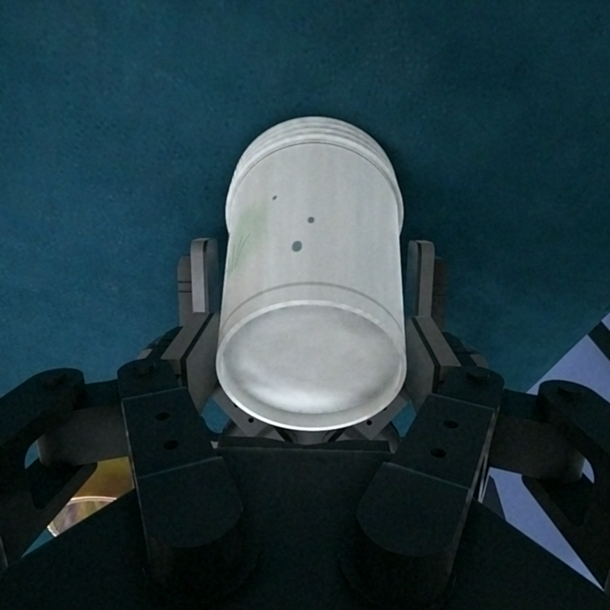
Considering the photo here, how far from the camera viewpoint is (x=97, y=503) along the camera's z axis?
0.361 meters

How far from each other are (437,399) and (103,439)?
0.074m

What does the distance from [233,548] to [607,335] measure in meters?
0.410

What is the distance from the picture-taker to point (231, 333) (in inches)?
4.95

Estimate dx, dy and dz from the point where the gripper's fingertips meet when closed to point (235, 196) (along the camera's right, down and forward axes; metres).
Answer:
(-0.029, -0.054, 0.030)

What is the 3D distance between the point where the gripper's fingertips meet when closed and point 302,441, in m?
0.074

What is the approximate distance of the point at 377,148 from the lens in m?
0.191

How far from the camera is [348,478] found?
79 mm

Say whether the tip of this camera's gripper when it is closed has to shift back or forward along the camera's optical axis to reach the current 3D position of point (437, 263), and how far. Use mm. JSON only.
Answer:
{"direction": "forward", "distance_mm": 44}

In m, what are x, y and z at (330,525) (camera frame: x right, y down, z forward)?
(0.004, 0.032, 0.070)

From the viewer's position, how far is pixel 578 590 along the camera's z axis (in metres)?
0.060

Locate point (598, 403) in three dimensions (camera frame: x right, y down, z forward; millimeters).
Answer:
(61, 20, 100)

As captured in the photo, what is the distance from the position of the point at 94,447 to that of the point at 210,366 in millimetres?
44

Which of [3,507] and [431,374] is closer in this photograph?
[3,507]

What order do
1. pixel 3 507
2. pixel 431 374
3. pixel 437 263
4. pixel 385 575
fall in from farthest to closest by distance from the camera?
pixel 437 263
pixel 431 374
pixel 3 507
pixel 385 575

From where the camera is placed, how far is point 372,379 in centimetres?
14.5

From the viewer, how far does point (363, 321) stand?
130 mm

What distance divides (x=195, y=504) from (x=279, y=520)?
1.5cm

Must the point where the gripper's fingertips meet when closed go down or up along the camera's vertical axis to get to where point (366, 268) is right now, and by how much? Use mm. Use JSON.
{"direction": "up", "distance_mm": 23}

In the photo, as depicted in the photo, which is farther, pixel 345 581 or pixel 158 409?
pixel 158 409

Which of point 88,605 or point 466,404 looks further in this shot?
point 466,404

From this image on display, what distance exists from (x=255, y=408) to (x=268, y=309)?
0.042 meters

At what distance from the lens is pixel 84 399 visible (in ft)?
0.358

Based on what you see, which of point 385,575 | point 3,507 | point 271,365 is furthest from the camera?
point 271,365

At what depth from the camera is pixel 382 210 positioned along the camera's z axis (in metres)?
0.163

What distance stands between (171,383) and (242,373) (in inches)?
1.56

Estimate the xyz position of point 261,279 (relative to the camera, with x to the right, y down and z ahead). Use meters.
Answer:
(-0.011, -0.007, 0.129)
